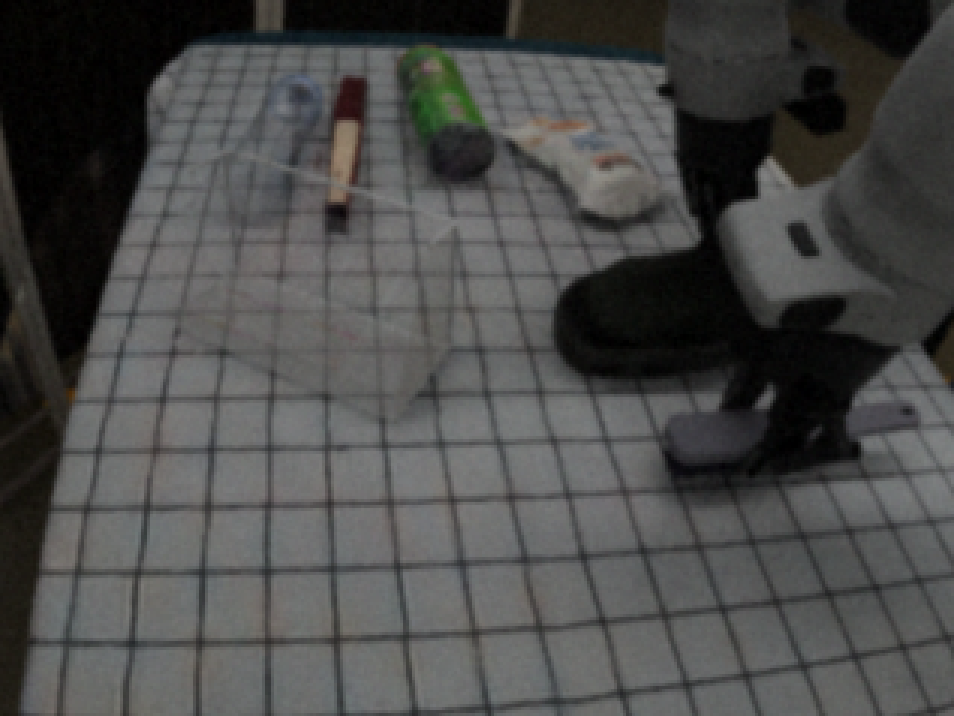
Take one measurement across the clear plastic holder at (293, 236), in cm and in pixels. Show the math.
Real size ~ 14.0 cm
Opposite edges: (283, 375), (344, 183)
Apparent size = sqrt((344 - 283)**2 + (375 - 183)**2) = 201 px
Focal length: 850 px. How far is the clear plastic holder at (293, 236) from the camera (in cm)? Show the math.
Depth = focal length * real size / apparent size = 850 * 14.0 / 201 = 59.2 cm
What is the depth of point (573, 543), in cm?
51.6
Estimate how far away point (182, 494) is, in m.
0.489
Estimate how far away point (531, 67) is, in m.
1.048
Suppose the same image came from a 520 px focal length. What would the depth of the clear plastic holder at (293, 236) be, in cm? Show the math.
Depth = focal length * real size / apparent size = 520 * 14.0 / 201 = 36.2 cm
